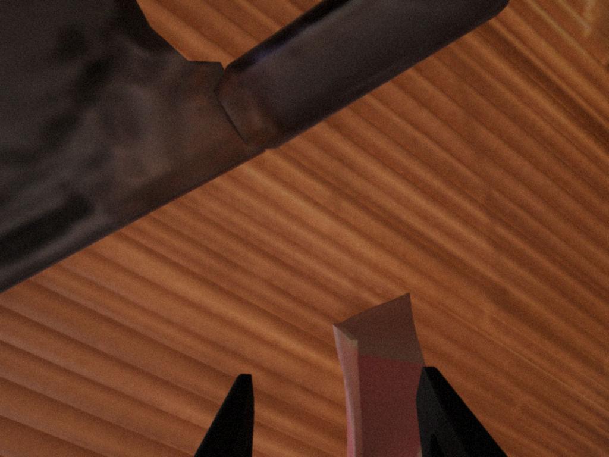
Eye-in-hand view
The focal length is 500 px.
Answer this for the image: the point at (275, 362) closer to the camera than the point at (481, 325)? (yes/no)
Yes
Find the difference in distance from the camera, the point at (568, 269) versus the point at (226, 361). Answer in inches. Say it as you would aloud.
Two inches
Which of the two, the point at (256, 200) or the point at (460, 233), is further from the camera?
The point at (460, 233)
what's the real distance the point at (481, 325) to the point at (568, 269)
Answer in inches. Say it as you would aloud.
Two inches
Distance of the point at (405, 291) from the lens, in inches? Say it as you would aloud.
Seven inches
